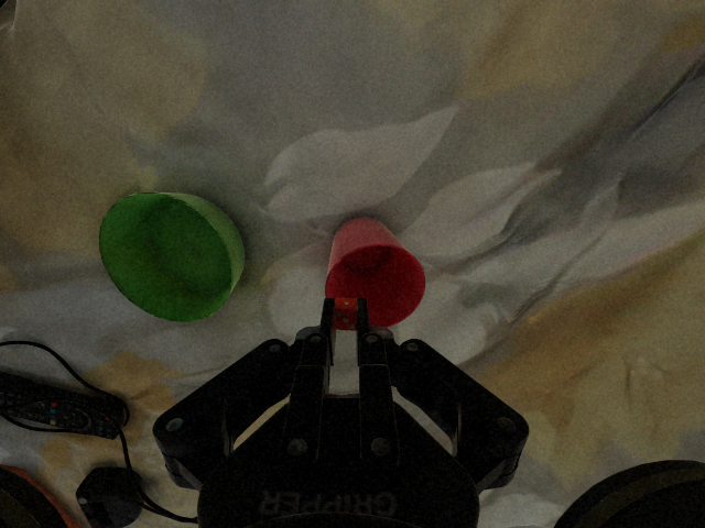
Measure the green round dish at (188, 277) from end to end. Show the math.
Real span ~ 12.4 cm
Edge pixels: (101, 257), (244, 257)
Apparent span = 244 - 101 = 143 px
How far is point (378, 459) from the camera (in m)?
0.092
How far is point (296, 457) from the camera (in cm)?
9.2
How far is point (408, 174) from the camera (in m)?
0.281
